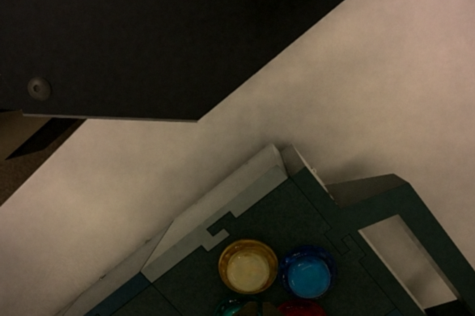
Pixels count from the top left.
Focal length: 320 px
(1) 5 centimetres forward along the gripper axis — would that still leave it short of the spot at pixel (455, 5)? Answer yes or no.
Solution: yes
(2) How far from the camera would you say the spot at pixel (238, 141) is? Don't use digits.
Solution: twenty-five centimetres
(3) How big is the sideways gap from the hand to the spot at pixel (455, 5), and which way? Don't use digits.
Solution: right by fourteen centimetres
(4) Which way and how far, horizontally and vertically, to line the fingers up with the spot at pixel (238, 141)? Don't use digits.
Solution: left by two centimetres, then up by six centimetres
